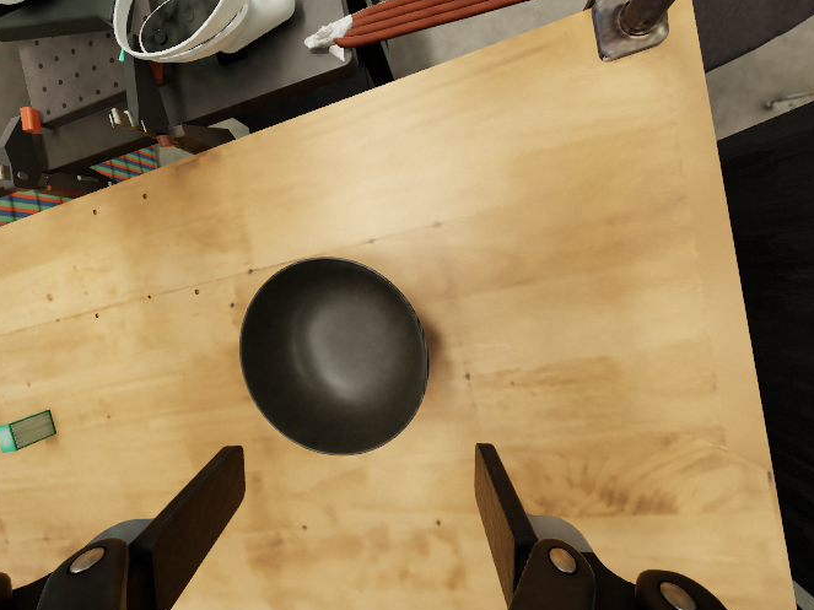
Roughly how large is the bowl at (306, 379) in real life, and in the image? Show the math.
Physical span: about 17.3 cm
Opposite edges: (333, 256), (333, 455)
Span in pixels = 455 - 256 = 199 px
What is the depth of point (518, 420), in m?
0.279
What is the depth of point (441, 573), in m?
0.306
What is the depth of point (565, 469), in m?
0.274
